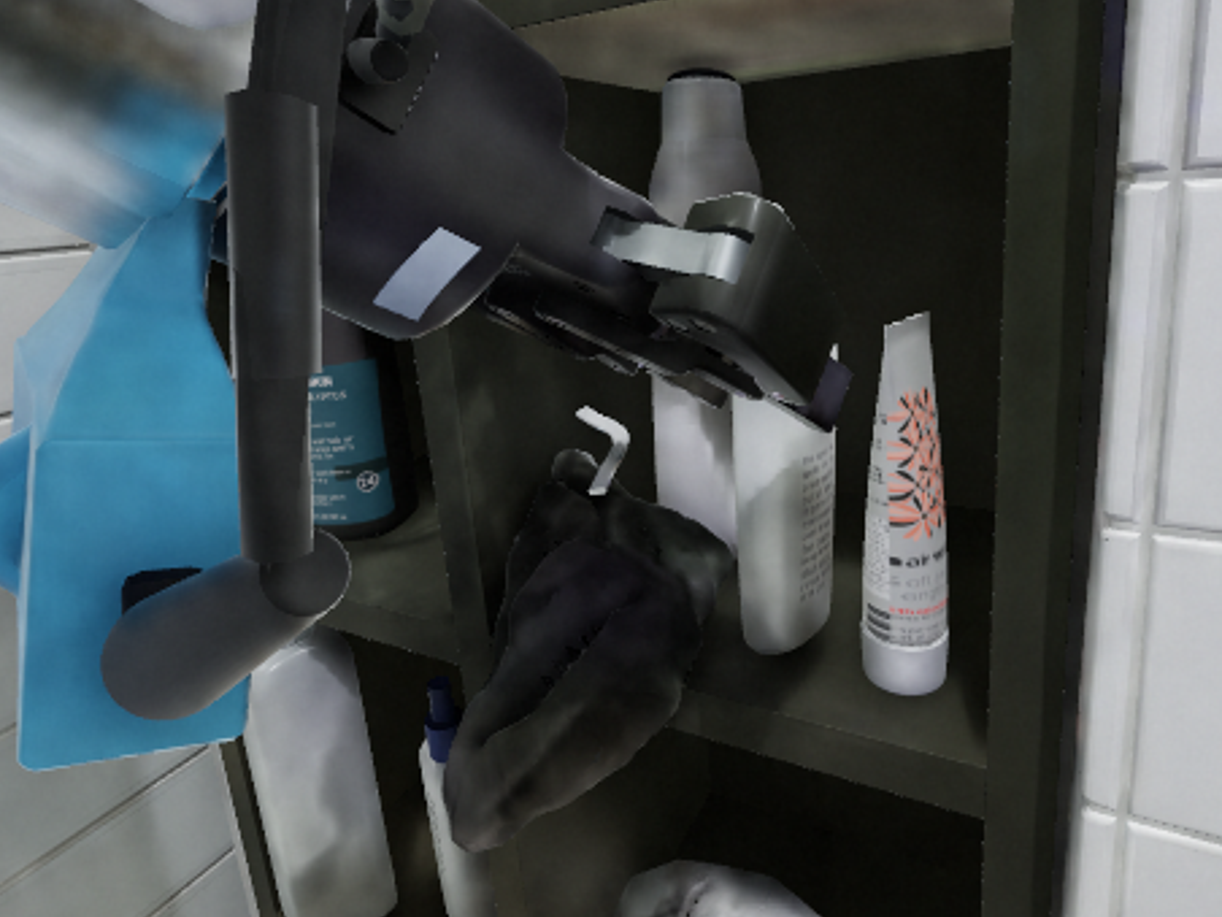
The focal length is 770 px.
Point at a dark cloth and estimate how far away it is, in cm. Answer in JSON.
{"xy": [563, 715], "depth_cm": 26.7}
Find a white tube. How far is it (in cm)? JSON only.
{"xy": [896, 518], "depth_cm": 25.0}
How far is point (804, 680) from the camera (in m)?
0.278
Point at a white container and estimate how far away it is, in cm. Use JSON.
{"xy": [777, 620], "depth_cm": 28.5}
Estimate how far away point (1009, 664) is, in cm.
22.0
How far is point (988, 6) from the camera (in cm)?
26.4
